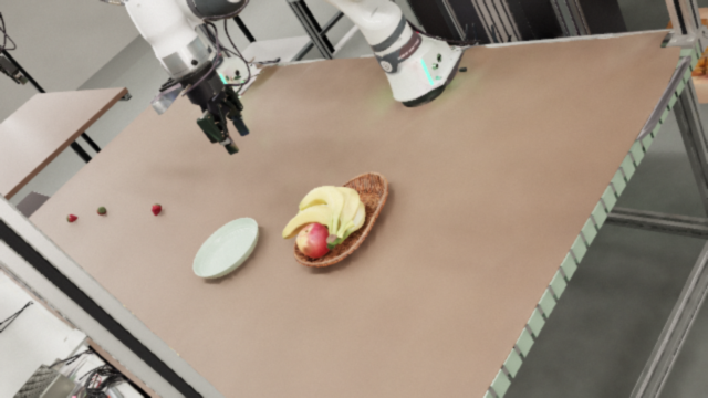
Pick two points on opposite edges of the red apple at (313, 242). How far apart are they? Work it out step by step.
Physical size: about 7.4 cm
Edges: (313, 223), (313, 257)
Size in pixels = 257 - 223 = 34 px
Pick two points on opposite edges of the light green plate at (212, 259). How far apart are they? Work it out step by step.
Physical size: about 19.5 cm
Edges: (199, 276), (254, 221)
Size in pixels = sqrt((254 - 199)^2 + (276 - 221)^2) = 78 px
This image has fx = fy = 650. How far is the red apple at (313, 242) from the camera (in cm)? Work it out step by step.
Depth = focal length * physical size / size in pixels = 650 * 7.4 / 34 = 141.5 cm
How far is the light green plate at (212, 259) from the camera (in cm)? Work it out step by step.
Depth = focal length * physical size / size in pixels = 650 * 19.5 / 78 = 162.5 cm
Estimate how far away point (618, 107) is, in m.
1.29
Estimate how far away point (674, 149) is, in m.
2.17
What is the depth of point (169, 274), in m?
1.75
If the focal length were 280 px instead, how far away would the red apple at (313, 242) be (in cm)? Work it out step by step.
Depth = focal length * physical size / size in pixels = 280 * 7.4 / 34 = 60.9 cm
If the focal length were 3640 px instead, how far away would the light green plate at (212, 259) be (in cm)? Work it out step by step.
Depth = focal length * physical size / size in pixels = 3640 * 19.5 / 78 = 910.0 cm
